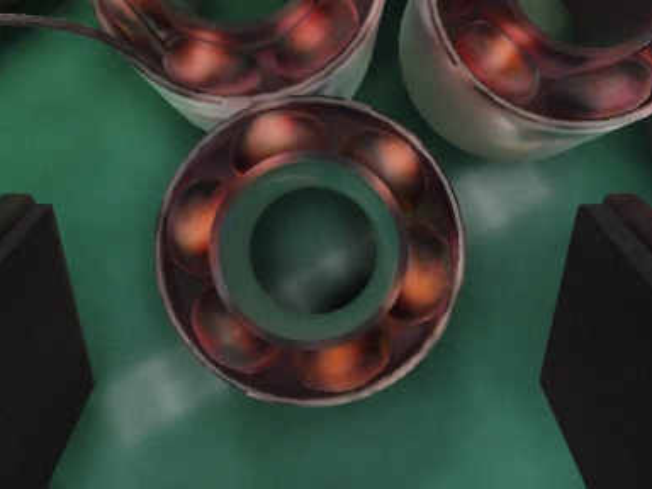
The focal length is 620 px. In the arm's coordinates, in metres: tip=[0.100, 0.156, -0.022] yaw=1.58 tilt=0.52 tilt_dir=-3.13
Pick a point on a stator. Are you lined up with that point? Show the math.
Stator: pixel (287, 364)
Where the gripper would land: (321, 283)
Error right in the picture ≈ -0.005 m
Error up in the picture ≈ -0.011 m
Picture right, in the arm's axes = (cos(yaw), sin(yaw)) = (cos(1.58), sin(1.58)) = (-0.009, 1.000)
Picture up, in the arm's axes = (-sin(yaw), cos(yaw)) = (-1.000, -0.009)
Move = error right * picture right + error up * picture up = -0.005 * (-0.009, 1.000) + (-0.011) * (-1.000, -0.009) = (0.011, -0.005) m
Target = tip + move = (0.100, 0.156) + (0.011, -0.005) = (0.111, 0.151) m
Distance to move = sqrt(0.011^2 + (-0.005)^2) = 0.012 m
Lined up (within 0.02 m)? 0.012 < 0.02, so yes
